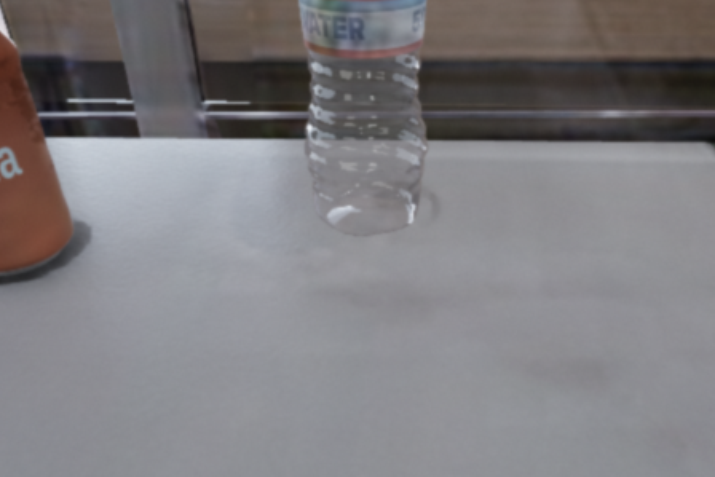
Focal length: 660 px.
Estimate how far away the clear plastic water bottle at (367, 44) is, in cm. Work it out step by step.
Actual size: about 5.9 cm
Edges: (304, 44), (422, 44)
Size in pixels = 422 - 304 = 118 px
Distance = focal length * actual size / size in pixels = 660 * 5.9 / 118 = 33.0 cm
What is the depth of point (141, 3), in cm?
46.6
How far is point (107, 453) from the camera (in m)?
0.253
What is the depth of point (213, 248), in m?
0.373
